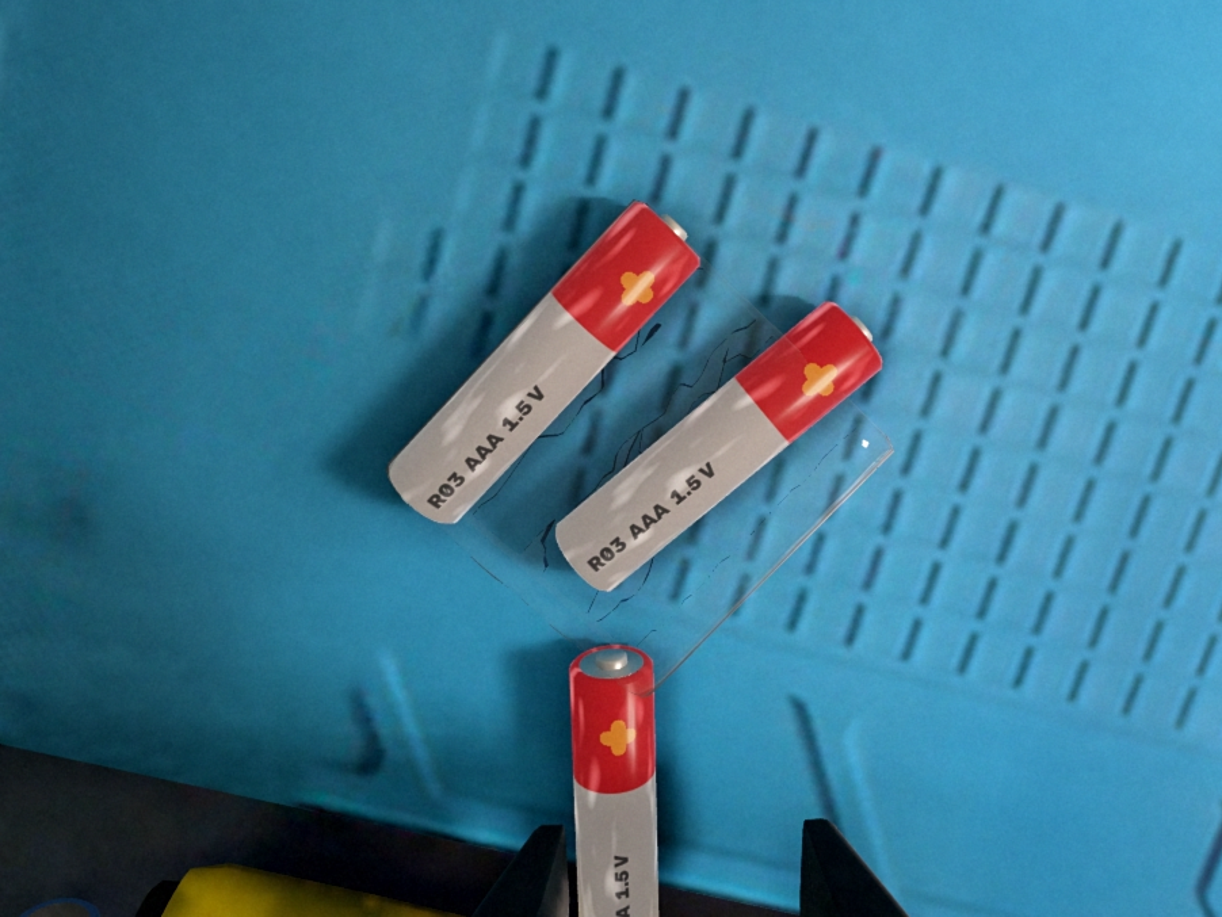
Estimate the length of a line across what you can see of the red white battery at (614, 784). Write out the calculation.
Real span ~ 1.0 cm
Opposite edges: (574, 786), (655, 783)
Apparent span = sqrt((655 - 574)**2 + (786 - 783)**2) = 81 px
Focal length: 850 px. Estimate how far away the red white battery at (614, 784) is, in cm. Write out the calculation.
Distance = focal length * real span / apparent span = 850 * 1.0 / 81 = 10.5 cm
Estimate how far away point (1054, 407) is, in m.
0.109
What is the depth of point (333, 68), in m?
0.098
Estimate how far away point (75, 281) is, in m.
0.101
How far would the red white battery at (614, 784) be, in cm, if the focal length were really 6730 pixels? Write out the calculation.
Distance = focal length * real span / apparent span = 6730 * 1.0 / 81 = 83.1 cm
